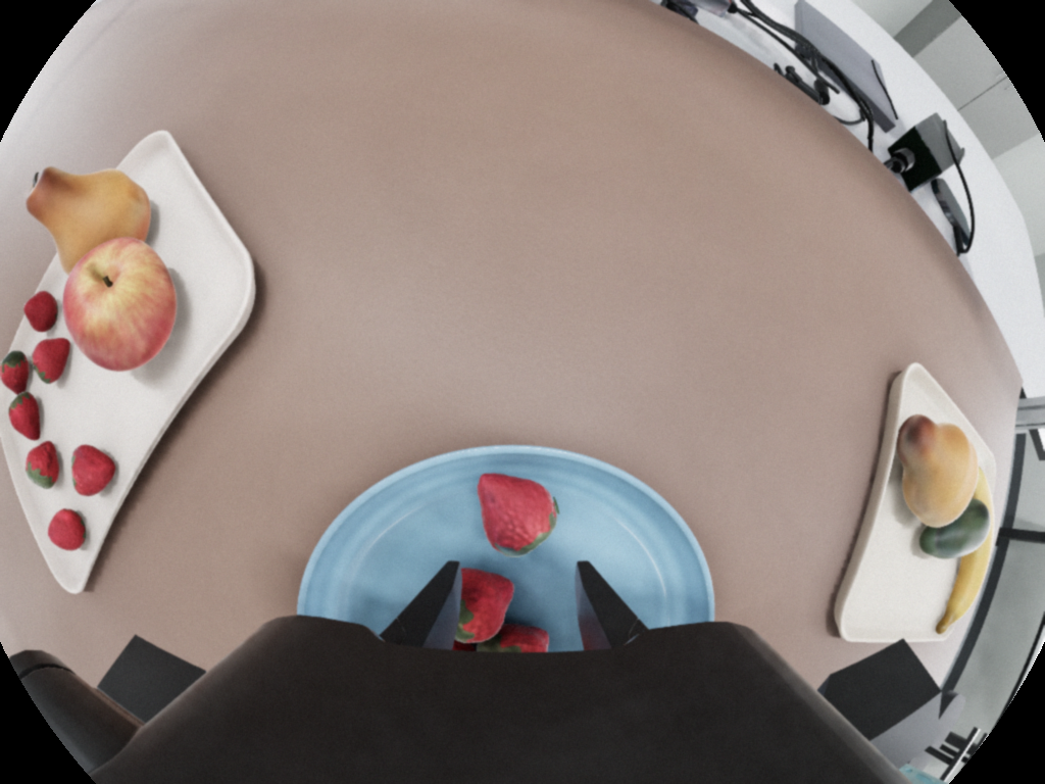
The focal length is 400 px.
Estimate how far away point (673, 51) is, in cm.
22.7
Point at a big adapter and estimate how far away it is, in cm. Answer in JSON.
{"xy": [905, 150], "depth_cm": 22.4}
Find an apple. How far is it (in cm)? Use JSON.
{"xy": [134, 296], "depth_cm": 12.6}
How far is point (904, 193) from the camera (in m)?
0.237
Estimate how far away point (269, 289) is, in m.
0.181
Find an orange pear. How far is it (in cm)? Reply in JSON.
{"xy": [935, 483], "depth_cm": 16.4}
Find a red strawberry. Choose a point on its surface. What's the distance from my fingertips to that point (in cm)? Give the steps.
Where the fingertips would meet: at (518, 572), depth ≈ 12.8 cm
Red strawberry: at (526, 527), depth ≈ 14.8 cm
Ahead = object depth - fingertip depth = 14.8 - 12.8 = 2.0 cm
Right of the fingertips ≈ 0.3 cm
Down from the fingertips ≈ -1.0 cm
Distance = √(ahead² + right² + down²) = √(2.0² + 0.3² + (-1.0)²) = 2.3 cm
